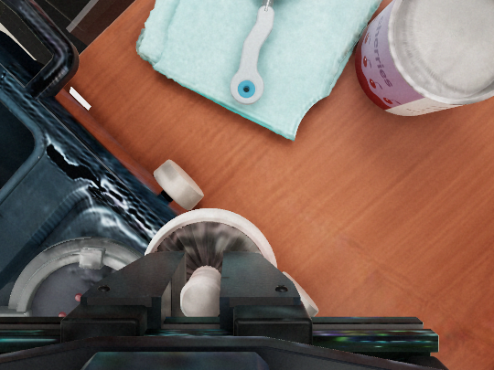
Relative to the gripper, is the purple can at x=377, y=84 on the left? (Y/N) N
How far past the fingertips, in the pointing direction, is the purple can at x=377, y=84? 3.5 inches
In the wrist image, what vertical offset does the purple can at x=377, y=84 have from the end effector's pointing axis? up by 3.2 inches
